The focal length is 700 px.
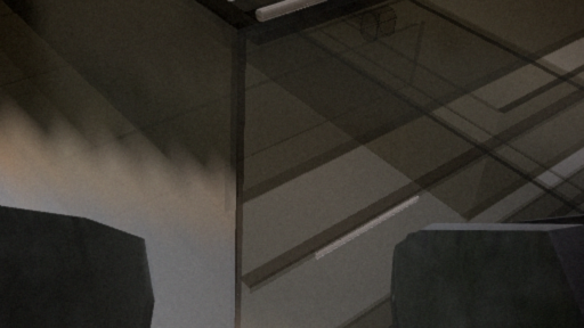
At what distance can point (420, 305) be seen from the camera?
0.245 feet

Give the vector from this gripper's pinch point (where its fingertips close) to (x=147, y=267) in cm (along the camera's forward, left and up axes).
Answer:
(0.3, 1.6, -0.6)

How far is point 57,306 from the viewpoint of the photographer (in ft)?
0.20

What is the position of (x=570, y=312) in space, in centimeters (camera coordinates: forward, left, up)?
(3.5, -1.4, -0.7)

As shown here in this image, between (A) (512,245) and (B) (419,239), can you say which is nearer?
(A) (512,245)

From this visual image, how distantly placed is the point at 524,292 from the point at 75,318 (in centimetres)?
4.2

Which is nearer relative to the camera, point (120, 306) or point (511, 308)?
point (511, 308)

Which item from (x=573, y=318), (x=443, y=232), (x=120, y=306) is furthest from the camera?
(x=120, y=306)

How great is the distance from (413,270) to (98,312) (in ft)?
0.11

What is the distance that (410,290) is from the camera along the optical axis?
82 millimetres

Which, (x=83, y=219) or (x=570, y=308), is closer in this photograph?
(x=570, y=308)

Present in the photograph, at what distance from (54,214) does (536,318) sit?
0.04 metres

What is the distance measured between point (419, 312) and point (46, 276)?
1.54 inches

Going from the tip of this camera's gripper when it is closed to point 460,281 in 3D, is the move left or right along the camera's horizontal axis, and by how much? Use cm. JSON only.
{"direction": "right", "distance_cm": 1.7}

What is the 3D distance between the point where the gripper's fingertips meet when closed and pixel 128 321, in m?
0.02

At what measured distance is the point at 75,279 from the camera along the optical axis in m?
0.07

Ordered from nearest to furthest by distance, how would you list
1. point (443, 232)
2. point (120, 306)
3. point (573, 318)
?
point (573, 318) < point (443, 232) < point (120, 306)

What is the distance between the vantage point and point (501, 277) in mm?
46

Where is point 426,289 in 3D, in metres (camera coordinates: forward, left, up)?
(0.070, -0.014, -0.013)

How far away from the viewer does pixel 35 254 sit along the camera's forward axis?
2.18 inches

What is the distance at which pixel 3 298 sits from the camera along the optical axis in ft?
0.16

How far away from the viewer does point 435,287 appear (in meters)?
0.07

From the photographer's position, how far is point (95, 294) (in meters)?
0.07

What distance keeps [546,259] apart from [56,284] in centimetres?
4.1

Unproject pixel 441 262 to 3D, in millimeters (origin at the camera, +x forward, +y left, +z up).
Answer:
(63, -13, -9)
